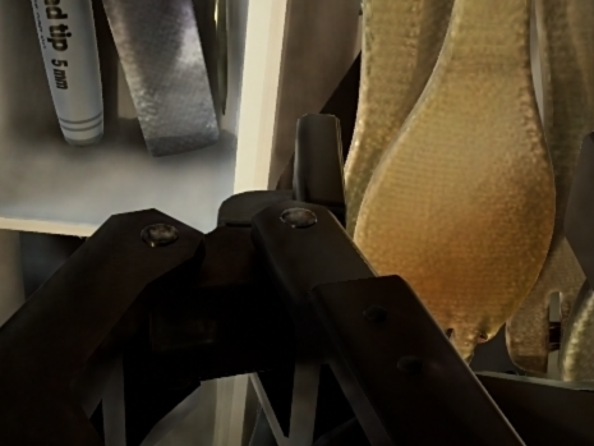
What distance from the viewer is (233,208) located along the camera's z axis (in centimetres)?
13.6

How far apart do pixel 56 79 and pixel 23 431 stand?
0.229 meters

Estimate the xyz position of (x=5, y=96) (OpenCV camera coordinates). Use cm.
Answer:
(-10.0, -4.3, 31.0)

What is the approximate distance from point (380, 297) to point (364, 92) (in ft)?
0.529

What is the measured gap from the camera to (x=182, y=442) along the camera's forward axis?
0.424m

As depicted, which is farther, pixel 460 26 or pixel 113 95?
pixel 113 95

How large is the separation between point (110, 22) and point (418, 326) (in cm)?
21.3

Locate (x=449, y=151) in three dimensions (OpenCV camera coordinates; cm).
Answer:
(4.2, -2.0, 25.0)

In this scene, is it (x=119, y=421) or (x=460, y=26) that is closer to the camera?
(x=119, y=421)

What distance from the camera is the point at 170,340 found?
0.388ft

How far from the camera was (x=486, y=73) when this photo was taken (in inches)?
9.21

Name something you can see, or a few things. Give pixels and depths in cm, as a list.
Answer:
- wooden spork (465, 238): 26.6 cm

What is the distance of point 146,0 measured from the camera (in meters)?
0.282

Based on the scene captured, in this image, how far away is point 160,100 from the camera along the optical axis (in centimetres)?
30.9

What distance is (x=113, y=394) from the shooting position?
104mm

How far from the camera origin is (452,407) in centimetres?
8.6

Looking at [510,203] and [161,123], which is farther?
[161,123]

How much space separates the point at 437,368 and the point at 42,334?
0.042 metres
